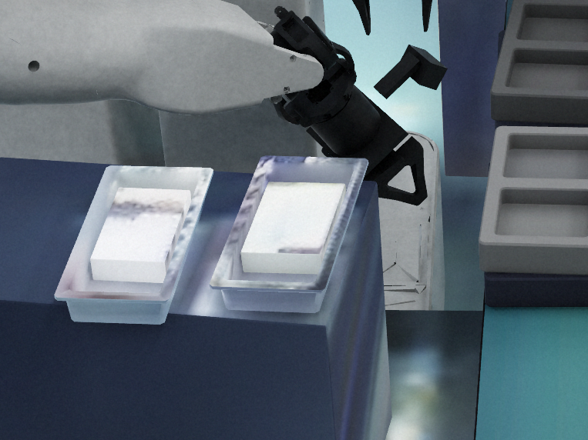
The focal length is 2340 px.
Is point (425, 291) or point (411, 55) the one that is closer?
point (411, 55)

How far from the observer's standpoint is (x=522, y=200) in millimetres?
1636

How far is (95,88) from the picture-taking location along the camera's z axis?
2.043m

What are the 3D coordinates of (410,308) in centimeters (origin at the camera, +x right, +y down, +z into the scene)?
(12.1, 9.3, 244.6)

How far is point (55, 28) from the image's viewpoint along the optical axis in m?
2.005

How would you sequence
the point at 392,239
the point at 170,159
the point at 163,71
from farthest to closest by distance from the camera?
1. the point at 392,239
2. the point at 170,159
3. the point at 163,71

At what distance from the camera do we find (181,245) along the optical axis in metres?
1.813

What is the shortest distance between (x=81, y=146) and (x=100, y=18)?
0.363 metres

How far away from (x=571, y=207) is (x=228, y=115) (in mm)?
761

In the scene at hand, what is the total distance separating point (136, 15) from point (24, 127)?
1.225 ft

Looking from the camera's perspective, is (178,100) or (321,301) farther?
(178,100)

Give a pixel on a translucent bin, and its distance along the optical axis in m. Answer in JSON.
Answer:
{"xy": [85, 293], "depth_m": 1.770}

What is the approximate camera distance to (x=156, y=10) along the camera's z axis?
206.8 centimetres

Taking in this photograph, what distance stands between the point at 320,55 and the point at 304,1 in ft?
0.483

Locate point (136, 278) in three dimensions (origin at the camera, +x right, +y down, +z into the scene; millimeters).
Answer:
(-122, 46, 1817)

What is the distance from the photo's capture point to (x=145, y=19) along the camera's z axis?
2053mm

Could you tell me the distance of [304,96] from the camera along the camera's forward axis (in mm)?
2204

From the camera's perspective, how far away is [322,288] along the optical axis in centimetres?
175.2
